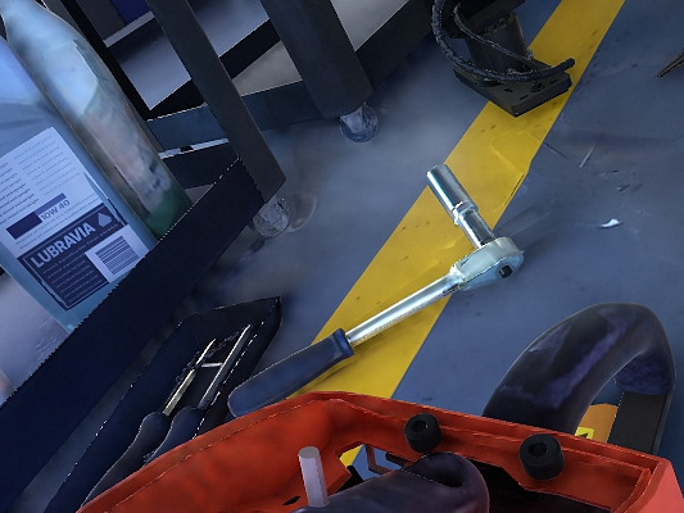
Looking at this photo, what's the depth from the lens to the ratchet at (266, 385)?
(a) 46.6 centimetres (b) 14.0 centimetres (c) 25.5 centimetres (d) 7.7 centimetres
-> a
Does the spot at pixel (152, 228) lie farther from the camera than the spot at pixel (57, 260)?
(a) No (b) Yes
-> b
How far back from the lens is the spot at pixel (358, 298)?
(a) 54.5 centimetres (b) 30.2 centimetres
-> a
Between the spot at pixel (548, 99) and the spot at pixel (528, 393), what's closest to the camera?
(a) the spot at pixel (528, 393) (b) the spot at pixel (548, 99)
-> a
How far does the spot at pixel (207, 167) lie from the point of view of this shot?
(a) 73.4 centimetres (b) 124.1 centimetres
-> a
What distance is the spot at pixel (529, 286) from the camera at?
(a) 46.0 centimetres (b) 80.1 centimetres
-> a
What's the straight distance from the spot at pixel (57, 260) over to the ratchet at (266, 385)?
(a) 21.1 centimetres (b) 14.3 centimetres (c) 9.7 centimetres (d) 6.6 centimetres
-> a
